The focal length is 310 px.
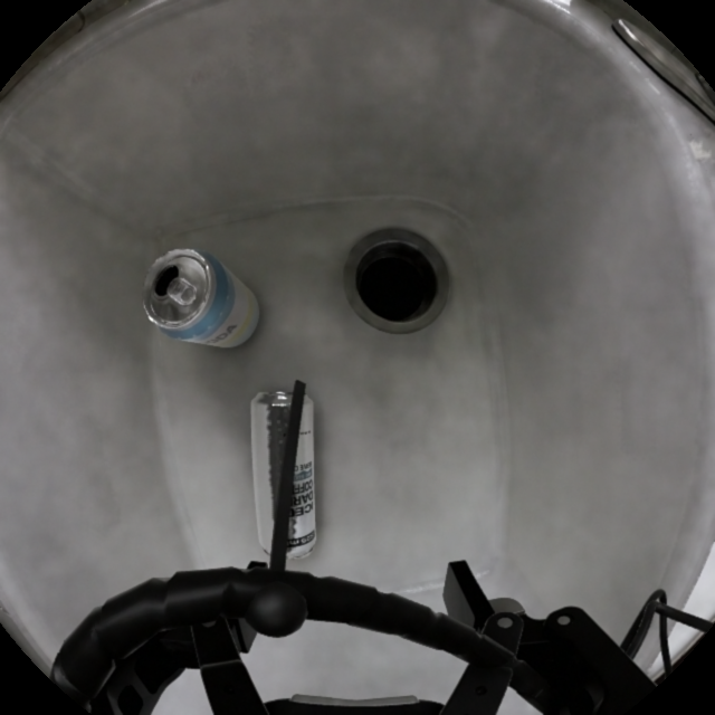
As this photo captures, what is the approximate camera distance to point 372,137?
0.202m

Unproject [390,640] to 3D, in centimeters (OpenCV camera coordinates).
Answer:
(3.3, 28.6, 21.5)

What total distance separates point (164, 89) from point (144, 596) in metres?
0.231

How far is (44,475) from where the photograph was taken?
4.73 inches

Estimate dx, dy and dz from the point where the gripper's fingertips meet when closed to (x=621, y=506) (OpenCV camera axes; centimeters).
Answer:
(17.3, 0.4, 1.9)

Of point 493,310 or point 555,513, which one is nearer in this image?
point 555,513

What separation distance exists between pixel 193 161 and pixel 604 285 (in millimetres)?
315

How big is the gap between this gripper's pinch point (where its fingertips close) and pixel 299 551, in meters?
0.161

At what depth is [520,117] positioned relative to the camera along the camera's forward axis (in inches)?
5.67

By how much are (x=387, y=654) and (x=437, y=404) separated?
267mm

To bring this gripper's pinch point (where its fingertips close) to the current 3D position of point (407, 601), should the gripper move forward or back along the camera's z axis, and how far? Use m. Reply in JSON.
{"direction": "back", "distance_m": 0.068}

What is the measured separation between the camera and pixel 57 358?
0.505 ft

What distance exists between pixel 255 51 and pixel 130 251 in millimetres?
237

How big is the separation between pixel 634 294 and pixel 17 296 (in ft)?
1.290

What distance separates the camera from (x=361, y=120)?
0.179 m

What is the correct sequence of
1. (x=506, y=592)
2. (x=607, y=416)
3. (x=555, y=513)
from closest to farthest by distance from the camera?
(x=607, y=416)
(x=555, y=513)
(x=506, y=592)

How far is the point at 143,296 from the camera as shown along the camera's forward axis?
0.170m

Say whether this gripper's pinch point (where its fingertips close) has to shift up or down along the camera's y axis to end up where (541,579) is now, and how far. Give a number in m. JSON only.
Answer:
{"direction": "down", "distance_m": 0.125}

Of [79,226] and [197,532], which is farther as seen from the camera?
[197,532]

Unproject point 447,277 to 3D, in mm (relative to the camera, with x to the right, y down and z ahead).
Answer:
(96, -85, 310)

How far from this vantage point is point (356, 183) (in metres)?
0.271

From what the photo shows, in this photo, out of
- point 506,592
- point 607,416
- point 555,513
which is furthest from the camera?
point 506,592

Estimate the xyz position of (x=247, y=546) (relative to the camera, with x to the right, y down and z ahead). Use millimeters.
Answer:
(-125, 215, 287)

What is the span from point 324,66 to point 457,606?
0.898ft

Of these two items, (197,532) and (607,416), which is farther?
(197,532)

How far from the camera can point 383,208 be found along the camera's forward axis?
0.303 m

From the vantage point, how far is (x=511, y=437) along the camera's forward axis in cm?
28.5
